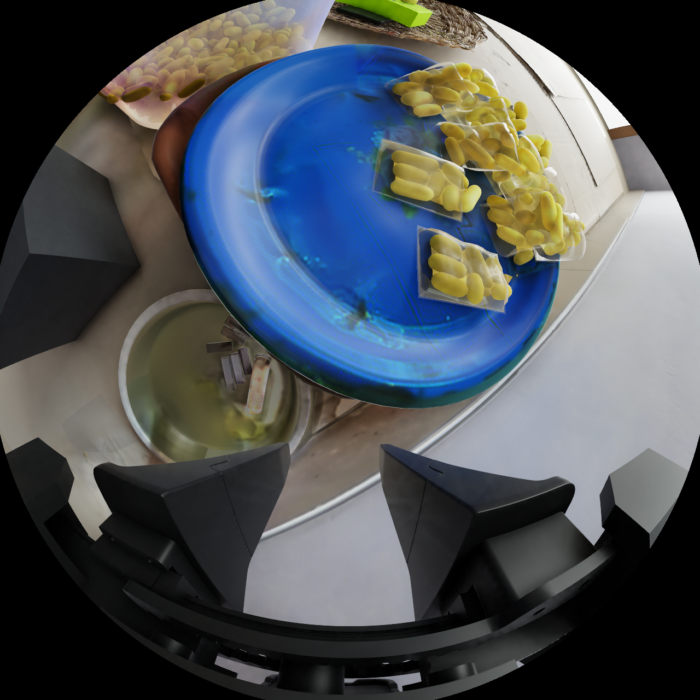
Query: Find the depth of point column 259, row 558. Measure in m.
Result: 0.153
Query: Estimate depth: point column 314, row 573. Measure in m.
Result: 0.127
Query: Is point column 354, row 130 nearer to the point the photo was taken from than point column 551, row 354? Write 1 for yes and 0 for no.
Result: 1
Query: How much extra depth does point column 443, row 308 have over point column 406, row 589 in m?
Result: 0.085
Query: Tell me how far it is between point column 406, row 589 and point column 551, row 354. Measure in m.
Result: 0.241
